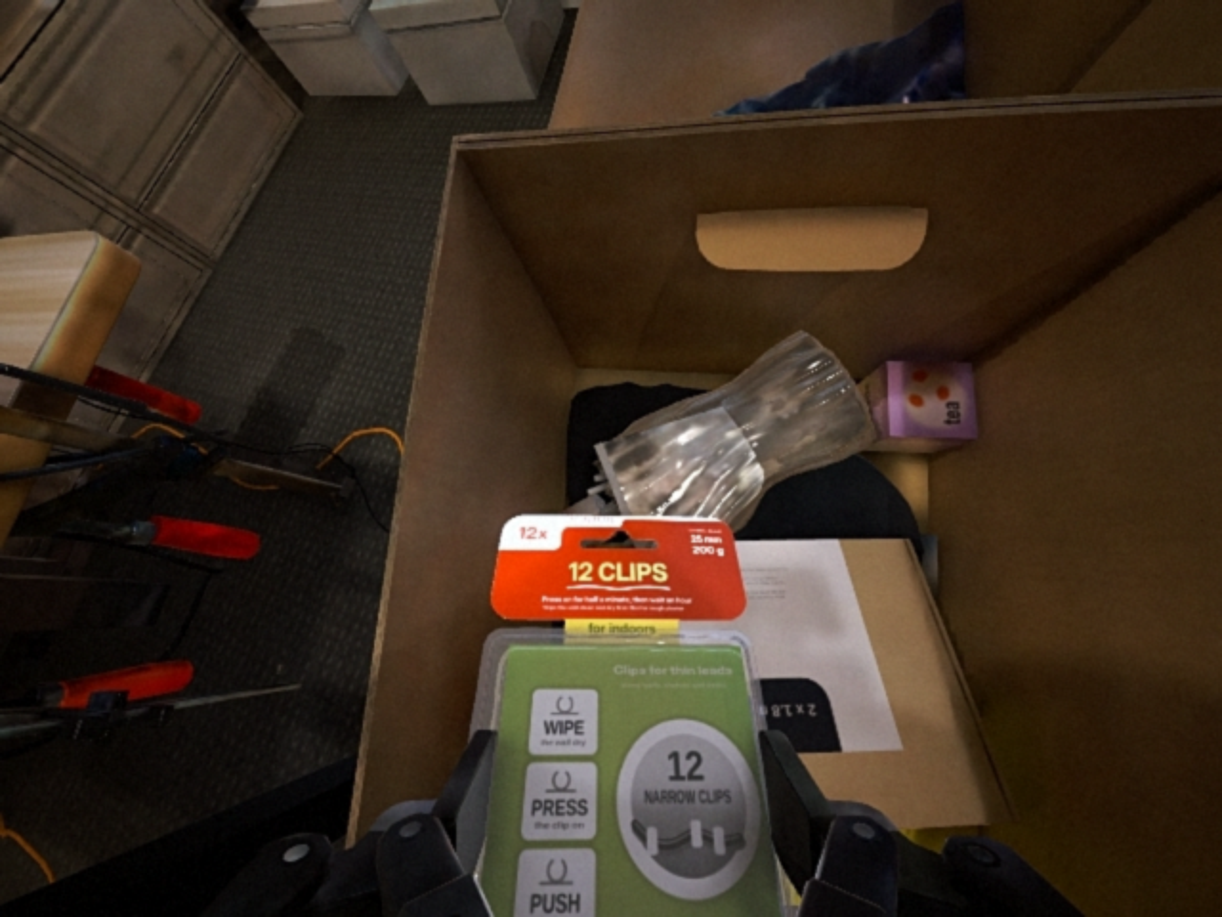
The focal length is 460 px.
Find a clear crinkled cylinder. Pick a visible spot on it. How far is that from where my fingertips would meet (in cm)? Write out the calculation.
Where the fingertips would meet: pixel (627, 745), depth ≈ 14.4 cm
Clear crinkled cylinder: pixel (760, 444), depth ≈ 30.3 cm
Ahead = object depth − fingertip depth = 30.3 − 14.4 = 15.9 cm
Right of the fingertips ≈ 9.5 cm
Down from the fingertips ≈ -10.0 cm
Straight-line distance = √(ahead² + right² + down²) = √(15.9² + 9.5² + (-10.0)²) = 21.0 cm
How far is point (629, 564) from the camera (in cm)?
18.6
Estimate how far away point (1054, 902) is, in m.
0.074
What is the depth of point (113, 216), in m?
1.247
